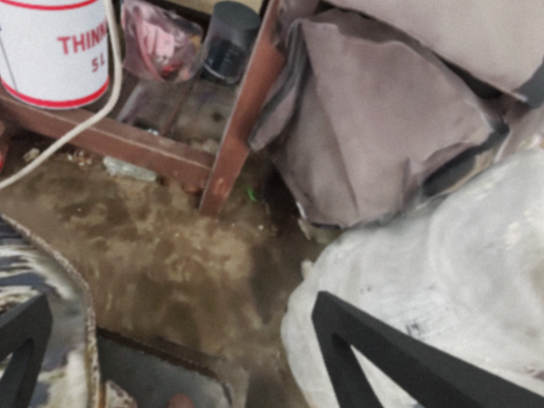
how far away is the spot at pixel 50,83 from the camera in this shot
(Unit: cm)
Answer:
Around 41.8 centimetres.
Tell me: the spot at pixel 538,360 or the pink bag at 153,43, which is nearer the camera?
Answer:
The spot at pixel 538,360 is nearer the lens.
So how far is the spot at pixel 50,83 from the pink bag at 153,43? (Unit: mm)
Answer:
Estimated: 210 millimetres.
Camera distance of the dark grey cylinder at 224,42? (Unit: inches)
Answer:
I'd say 24.2 inches.
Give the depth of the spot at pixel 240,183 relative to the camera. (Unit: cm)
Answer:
Depth: 74.5 centimetres.
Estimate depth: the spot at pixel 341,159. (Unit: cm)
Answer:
It's roughly 39.2 centimetres from the lens.
